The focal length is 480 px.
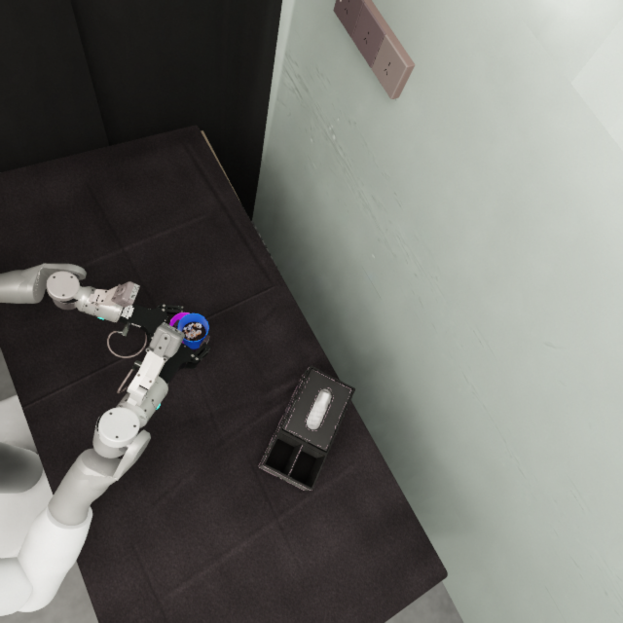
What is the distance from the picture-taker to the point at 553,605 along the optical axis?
4.106ft

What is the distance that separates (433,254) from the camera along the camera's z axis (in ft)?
3.72

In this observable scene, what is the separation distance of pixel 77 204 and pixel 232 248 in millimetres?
431

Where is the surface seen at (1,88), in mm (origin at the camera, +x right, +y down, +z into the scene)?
(-727, -524, 1115)

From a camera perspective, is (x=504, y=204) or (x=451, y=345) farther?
(x=451, y=345)

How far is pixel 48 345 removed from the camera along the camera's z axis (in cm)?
115.5

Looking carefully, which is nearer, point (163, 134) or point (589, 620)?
point (589, 620)

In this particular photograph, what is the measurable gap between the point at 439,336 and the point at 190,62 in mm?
1000

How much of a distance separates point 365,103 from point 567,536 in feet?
3.67

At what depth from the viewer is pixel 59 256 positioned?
1.24 meters

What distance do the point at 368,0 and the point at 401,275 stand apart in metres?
0.64

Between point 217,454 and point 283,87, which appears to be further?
point 283,87

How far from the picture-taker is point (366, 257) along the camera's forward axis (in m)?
1.43

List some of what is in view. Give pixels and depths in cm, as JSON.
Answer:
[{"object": "blue cup", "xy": [191, 315], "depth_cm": 97.0}, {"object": "black leather tissue box", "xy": [301, 459], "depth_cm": 118.3}]

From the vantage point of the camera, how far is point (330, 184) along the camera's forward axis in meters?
1.45

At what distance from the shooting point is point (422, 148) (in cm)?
102.6

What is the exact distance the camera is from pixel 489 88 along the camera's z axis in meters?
0.82

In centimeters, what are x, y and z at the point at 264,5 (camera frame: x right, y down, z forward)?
(-12.5, -80.9, 125.7)
